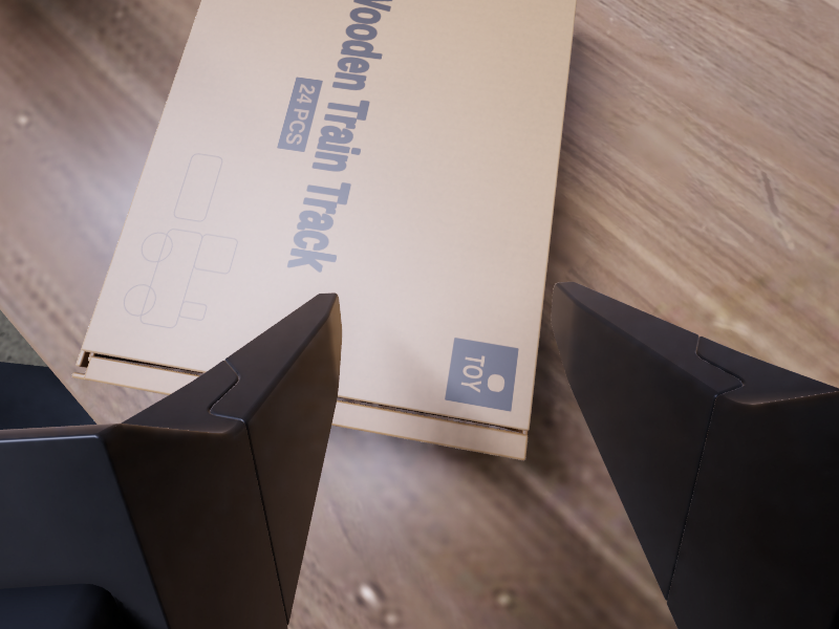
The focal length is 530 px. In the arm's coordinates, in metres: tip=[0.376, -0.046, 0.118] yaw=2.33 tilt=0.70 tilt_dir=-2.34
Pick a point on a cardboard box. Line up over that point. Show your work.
Cardboard box: at (331, 18)
Where the gripper would land: (443, 340)
Gap right in the picture ≈ -0.034 m
Gap up in the picture ≈ 0.123 m
Picture right, in the arm's axes = (cos(yaw), sin(yaw)) = (cos(2.33), sin(2.33)) = (-0.688, 0.725)
Picture up, in the arm's axes = (-sin(yaw), cos(yaw)) = (-0.725, -0.688)
Move = gap right × picture right + gap up × picture up = -0.034 × (-0.688, 0.725) + 0.123 × (-0.725, -0.688) = (-0.066, -0.109) m
Target = tip + move = (0.376, -0.046) + (-0.066, -0.109) = (0.310, -0.155) m
Length of the move = √((-0.066)² + (-0.109)²) = 0.127 m
Lined up before the move (within 0.02 m)? 0.127 ≥ 0.02, so no
